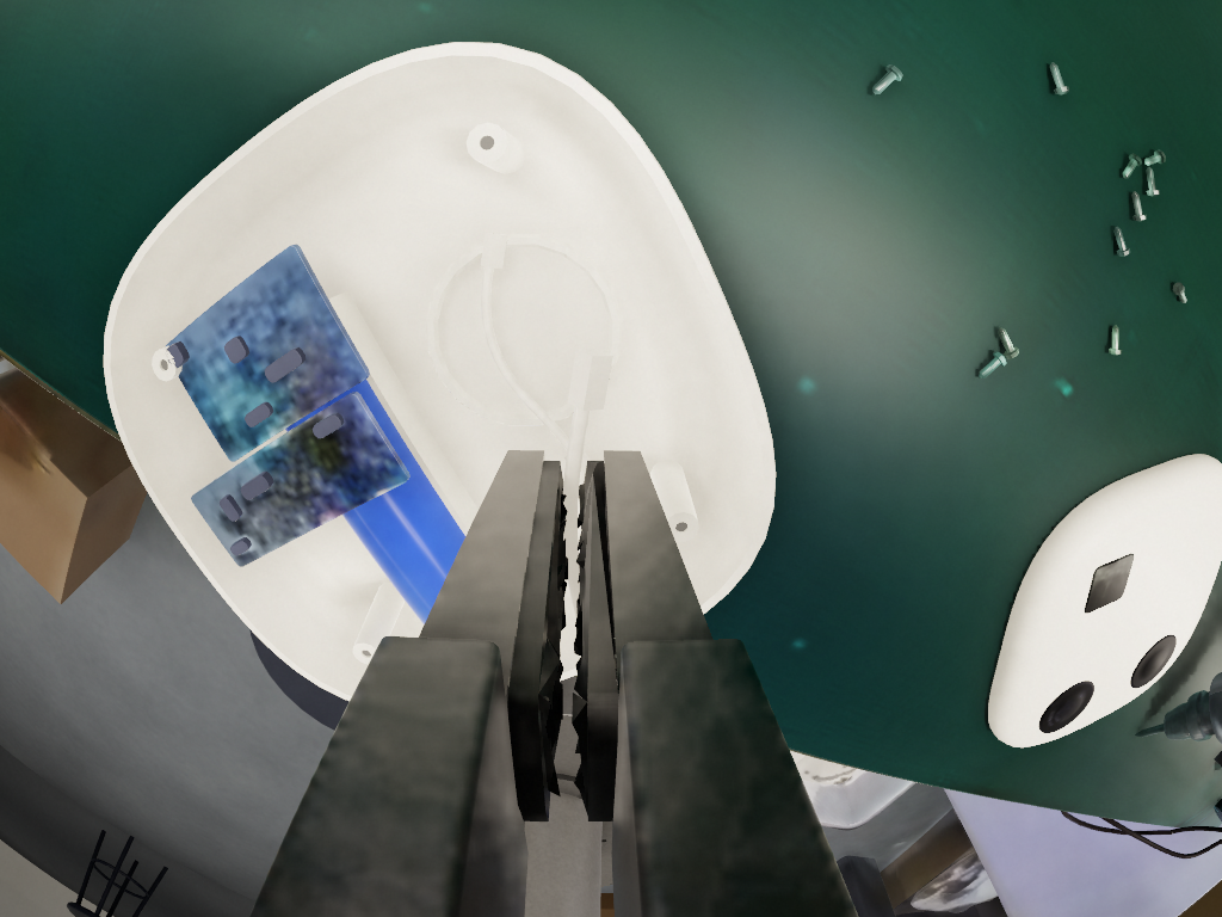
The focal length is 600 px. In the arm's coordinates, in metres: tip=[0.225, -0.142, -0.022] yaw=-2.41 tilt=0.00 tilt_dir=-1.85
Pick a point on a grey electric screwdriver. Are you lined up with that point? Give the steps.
Grey electric screwdriver: pixel (1195, 725)
Where the gripper would land: (578, 406)
Offset right in the picture: about 0.257 m
Offset up in the picture: about -0.124 m
Picture right, in the arm's axes = (cos(yaw), sin(yaw)) = (cos(-2.41), sin(-2.41)) = (-0.744, -0.668)
Picture up, in the arm's axes = (-sin(yaw), cos(yaw)) = (0.668, -0.744)
Move = offset right * picture right + offset up * picture up = 0.257 * (-0.744, -0.668) + (-0.124) * (0.668, -0.744) = (-0.274, -0.079) m
Target = tip + move = (0.225, -0.142) + (-0.274, -0.079) = (-0.049, -0.221) m
Length of the move = sqrt((-0.274)^2 + (-0.079)^2) = 0.285 m
Lined up (within 0.02 m)? 0.285 >= 0.02, so no
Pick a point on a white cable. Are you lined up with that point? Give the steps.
White cable: pixel (489, 254)
Where the gripper would land: (578, 406)
Offset right in the picture: about -0.015 m
Offset up in the picture: about 0.028 m
Picture right, in the arm's axes = (cos(yaw), sin(yaw)) = (cos(-2.41), sin(-2.41)) = (-0.744, -0.668)
Picture up, in the arm's axes = (-sin(yaw), cos(yaw)) = (0.668, -0.744)
Move = offset right * picture right + offset up * picture up = -0.015 * (-0.744, -0.668) + 0.028 * (0.668, -0.744) = (0.030, -0.011) m
Target = tip + move = (0.225, -0.142) + (0.030, -0.011) = (0.255, -0.153) m
Length of the move = sqrt(0.030^2 + (-0.011)^2) = 0.032 m
Lined up (within 0.02 m)? 0.032 >= 0.02, so no
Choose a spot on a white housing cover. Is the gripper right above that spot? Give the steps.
White housing cover: pixel (1071, 662)
Where the gripper would land: (578, 406)
Offset right in the picture: about 0.151 m
Offset up in the picture: about -0.076 m
Picture right, in the arm's axes = (cos(yaw), sin(yaw)) = (cos(-2.41), sin(-2.41)) = (-0.744, -0.668)
Picture up, in the arm's axes = (-sin(yaw), cos(yaw)) = (0.668, -0.744)
Move = offset right * picture right + offset up * picture up = 0.151 * (-0.744, -0.668) + (-0.076) * (0.668, -0.744) = (-0.163, -0.044) m
Target = tip + move = (0.225, -0.142) + (-0.163, -0.044) = (0.062, -0.186) m
Length of the move = sqrt((-0.163)^2 + (-0.044)^2) = 0.169 m
Lined up (within 0.02 m)? 0.169 >= 0.02, so no
